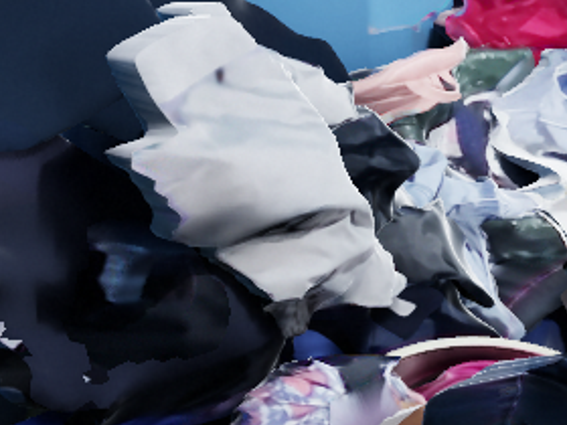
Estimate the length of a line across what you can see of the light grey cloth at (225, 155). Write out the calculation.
Actual size ≈ 32.6 cm
Edge pixels: (147, 28), (320, 309)
Size in pixels = √((320 - 147)² + (309 - 28)²) = 330 px
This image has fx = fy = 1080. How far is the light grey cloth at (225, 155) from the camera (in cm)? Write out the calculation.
Depth = focal length · actual size / size in pixels = 1080 · 32.6 / 330 = 106.7 cm
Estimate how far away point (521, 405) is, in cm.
91.5
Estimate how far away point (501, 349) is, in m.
1.17
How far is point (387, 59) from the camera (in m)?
2.10
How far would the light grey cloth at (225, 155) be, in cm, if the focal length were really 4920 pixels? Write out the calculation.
Depth = focal length · actual size / size in pixels = 4920 · 32.6 / 330 = 486.0 cm
